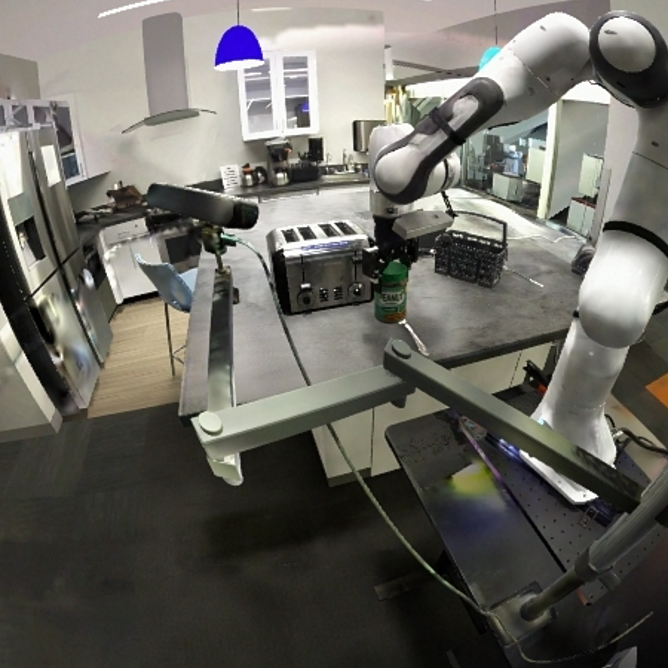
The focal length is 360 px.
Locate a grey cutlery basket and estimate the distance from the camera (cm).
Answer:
[483,259], 104.0 cm

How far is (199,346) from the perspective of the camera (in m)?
0.881

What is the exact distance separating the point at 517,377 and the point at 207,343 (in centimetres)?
133.7

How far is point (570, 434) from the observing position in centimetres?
50.2

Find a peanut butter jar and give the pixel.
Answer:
[397,296]

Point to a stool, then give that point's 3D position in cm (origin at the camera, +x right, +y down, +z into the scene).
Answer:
[167,282], at (-82.2, -25.6, 165.5)

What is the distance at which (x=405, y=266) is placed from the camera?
771 millimetres

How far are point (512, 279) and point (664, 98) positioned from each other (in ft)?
3.112

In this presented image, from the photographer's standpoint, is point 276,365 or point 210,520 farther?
point 210,520

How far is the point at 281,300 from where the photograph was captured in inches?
37.63

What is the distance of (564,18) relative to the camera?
275 mm

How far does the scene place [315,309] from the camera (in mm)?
986

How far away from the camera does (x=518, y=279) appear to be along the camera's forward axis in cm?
113.6

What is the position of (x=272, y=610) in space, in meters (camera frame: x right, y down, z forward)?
(-0.240, 1.044, 1.084)

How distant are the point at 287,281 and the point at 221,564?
1185mm

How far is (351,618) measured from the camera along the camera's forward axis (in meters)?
1.055

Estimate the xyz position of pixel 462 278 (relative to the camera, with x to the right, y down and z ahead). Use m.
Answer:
(0.416, -0.183, 1.124)

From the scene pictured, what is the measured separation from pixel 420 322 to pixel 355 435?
65.8 centimetres

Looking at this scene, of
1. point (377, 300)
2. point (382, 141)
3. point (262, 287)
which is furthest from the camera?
point (262, 287)

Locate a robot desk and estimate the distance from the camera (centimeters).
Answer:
(594, 576), 23.7 centimeters

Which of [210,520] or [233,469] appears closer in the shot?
[233,469]
